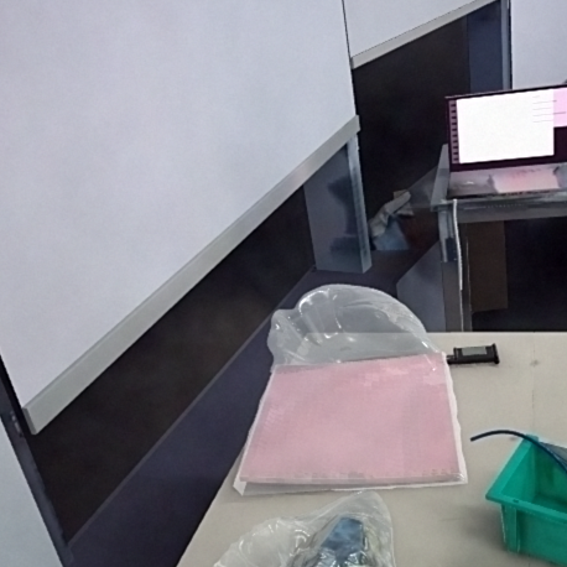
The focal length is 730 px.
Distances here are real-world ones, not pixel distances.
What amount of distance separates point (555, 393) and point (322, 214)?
4.316 ft

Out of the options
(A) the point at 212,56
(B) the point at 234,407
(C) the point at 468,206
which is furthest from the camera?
(C) the point at 468,206

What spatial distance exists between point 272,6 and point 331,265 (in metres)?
0.921

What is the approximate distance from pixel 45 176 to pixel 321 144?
3.251 feet

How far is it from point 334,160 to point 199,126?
0.876 metres

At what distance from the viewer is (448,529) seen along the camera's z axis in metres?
0.830

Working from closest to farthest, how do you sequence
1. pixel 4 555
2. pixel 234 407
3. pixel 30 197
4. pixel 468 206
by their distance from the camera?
pixel 4 555 → pixel 30 197 → pixel 234 407 → pixel 468 206

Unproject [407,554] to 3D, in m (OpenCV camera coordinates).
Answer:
(0.142, 0.308, 0.806)

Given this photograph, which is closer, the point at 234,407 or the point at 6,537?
the point at 6,537

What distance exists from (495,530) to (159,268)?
692 mm

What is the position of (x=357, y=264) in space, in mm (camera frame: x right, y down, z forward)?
(232, -58, 2281)

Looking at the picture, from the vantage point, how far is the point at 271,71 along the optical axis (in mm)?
1610

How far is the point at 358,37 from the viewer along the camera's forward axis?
2.075 m

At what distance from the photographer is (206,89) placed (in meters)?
1.367

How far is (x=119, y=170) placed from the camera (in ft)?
3.742

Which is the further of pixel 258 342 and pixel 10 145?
pixel 258 342

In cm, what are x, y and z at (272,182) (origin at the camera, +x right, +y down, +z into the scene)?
(-2.2, -22.1, 162.5)

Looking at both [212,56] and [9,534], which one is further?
[212,56]

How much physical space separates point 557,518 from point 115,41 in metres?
0.902

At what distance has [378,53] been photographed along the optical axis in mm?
2163

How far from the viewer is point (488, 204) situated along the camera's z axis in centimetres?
194.3

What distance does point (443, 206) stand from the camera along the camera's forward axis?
197.4 cm

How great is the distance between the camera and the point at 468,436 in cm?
98.3
